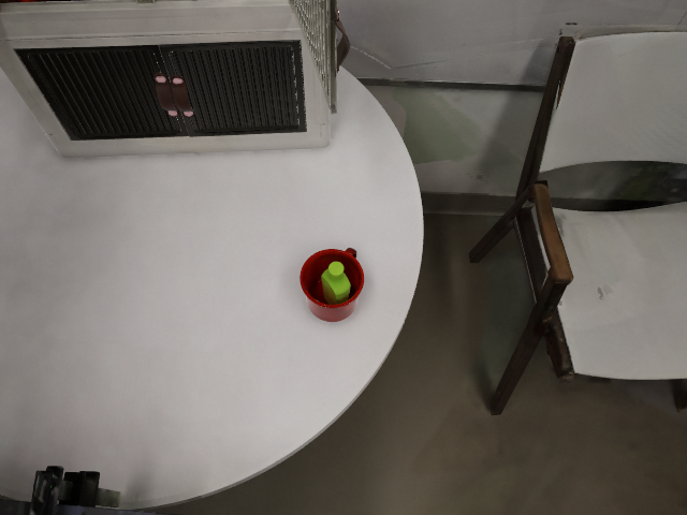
(1) Ranking the spot at <532, 252> and the green bottle at <334, 278> by distance from the camera, which comes out farther?
Solution: the spot at <532, 252>
(2) For my depth test, please say which of the spot at <308, 509> and the spot at <40, 452> is the farther object.
Solution: the spot at <308, 509>
(3) what is distance of the spot at <157, 233> to the camera
Solution: 1.003 meters
(4) How far into the scene is the spot at <377, 344>, counting from the camera?
Solution: 0.924 meters
(5) Estimate how far from the lens the spot at <98, 175> is.
Solution: 1.051 meters
(6) what is distance of the spot at <549, 28> to the camera
Solution: 1.226 meters
